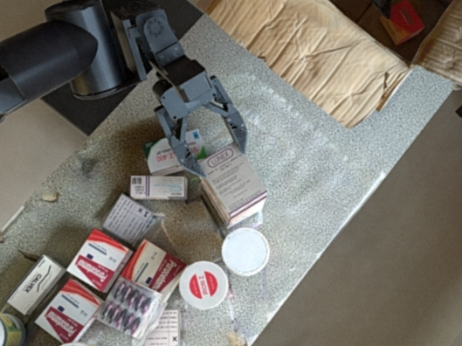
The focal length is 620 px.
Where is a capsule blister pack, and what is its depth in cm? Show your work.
Location: (136, 304)
Endpoints: (105, 300), (157, 326)
Apparent size = √((157 - 105)² + (326 - 300)²) = 58 px
Real size ≈ 9.9 cm
Distance from the camera = focal length · real size / apparent size = 620 · 9.9 / 58 = 105.8 cm
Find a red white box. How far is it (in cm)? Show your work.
Location: (152, 263)
Endpoints: (132, 257), (176, 286)
Apparent size = √((176 - 132)² + (286 - 257)²) = 53 px
Real size ≈ 9.2 cm
Distance from the camera = focal length · real size / apparent size = 620 · 9.2 / 53 = 107.6 cm
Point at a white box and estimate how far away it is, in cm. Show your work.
Location: (142, 190)
Endpoints: (130, 187), (187, 188)
Apparent size = √((187 - 130)² + (188 - 187)²) = 57 px
Real size ≈ 10.1 cm
Distance from the camera = focal length · real size / apparent size = 620 · 10.1 / 57 = 109.9 cm
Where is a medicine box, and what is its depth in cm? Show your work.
Location: (236, 183)
Endpoints: (215, 152), (249, 205)
Apparent size = √((249 - 215)² + (205 - 152)²) = 63 px
Real size ≈ 10.2 cm
Distance from the camera = focal length · real size / apparent size = 620 · 10.2 / 63 = 100.4 cm
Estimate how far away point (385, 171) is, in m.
1.185
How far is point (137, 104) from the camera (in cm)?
115.9
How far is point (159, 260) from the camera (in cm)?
108.8
